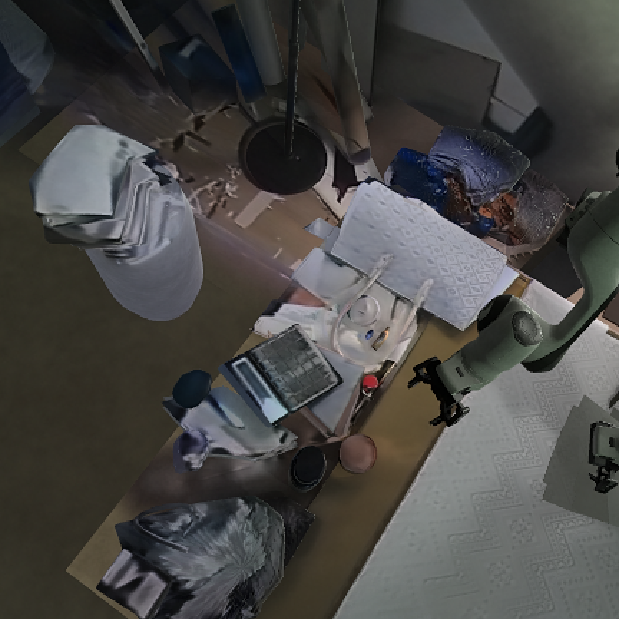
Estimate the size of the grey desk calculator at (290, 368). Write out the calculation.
Real span ≈ 20.1 cm
Edge pixels: (242, 399), (319, 350)
Span in the image = √((319 − 242)² + (399 − 350)²) = 91 px
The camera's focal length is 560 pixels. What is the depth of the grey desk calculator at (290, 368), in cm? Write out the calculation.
Depth = focal length × real span / span in the image = 560 × 20.1 / 91 = 123.7 cm
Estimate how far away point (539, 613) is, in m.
1.248
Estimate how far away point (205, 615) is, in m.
1.123
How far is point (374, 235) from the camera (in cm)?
152.4
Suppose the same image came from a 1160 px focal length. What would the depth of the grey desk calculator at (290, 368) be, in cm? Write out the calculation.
Depth = focal length × real span / span in the image = 1160 × 20.1 / 91 = 256.2 cm
